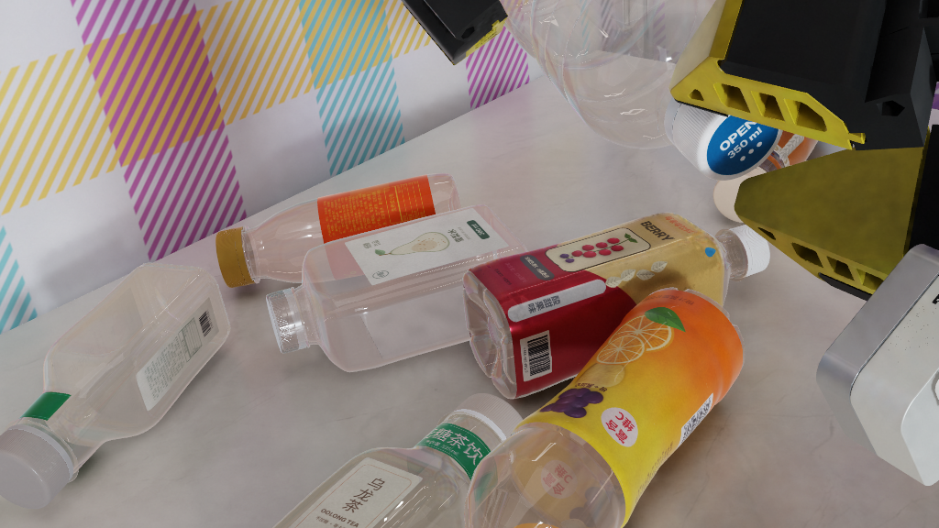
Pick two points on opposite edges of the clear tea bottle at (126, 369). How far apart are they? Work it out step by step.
True span ≈ 7.0 cm
Edges: (73, 325), (171, 406)
Span in pixels = √((171 − 73)² + (406 − 325)²) = 127 px
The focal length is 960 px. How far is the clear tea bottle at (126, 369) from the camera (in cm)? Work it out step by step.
Distance from the camera = focal length × true span / span in pixels = 960 × 7.0 / 127 = 52.9 cm
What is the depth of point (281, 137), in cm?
77.2
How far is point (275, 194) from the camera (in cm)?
78.2
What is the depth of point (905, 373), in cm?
20.5
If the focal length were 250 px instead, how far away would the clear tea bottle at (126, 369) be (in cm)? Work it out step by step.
Distance from the camera = focal length × true span / span in pixels = 250 × 7.0 / 127 = 13.8 cm
